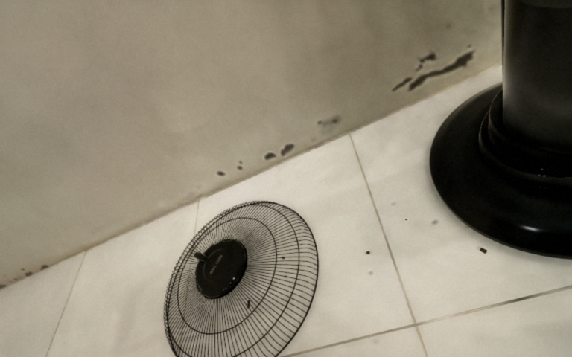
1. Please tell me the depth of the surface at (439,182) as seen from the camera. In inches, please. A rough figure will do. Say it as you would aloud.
Nineteen inches.
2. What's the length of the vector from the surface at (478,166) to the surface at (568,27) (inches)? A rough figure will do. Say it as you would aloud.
Nine inches.
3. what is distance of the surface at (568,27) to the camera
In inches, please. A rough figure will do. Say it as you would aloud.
Ten inches.
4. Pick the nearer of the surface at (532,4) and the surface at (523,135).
The surface at (532,4).
